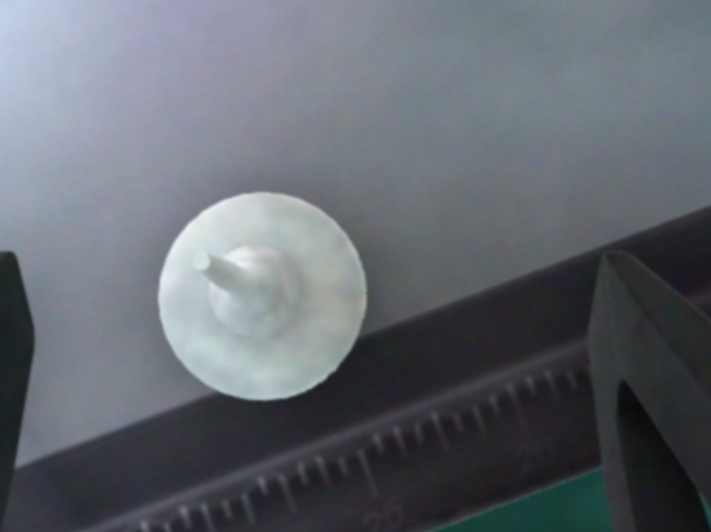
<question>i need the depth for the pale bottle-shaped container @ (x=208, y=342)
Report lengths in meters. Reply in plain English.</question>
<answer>Measured from the camera, the pale bottle-shaped container @ (x=208, y=342) is 0.123 meters away.</answer>
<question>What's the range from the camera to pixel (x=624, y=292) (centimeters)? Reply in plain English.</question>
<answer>The distance from the camera to pixel (x=624, y=292) is 11.3 centimeters.</answer>
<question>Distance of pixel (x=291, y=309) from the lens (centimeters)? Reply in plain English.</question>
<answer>The depth of pixel (x=291, y=309) is 12.0 centimeters.</answer>
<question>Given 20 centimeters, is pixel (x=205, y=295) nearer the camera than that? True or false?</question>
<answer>true</answer>
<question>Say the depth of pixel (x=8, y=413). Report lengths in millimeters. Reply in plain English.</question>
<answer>The distance from the camera to pixel (x=8, y=413) is 123 millimeters.</answer>
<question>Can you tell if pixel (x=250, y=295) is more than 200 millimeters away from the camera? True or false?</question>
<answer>false</answer>
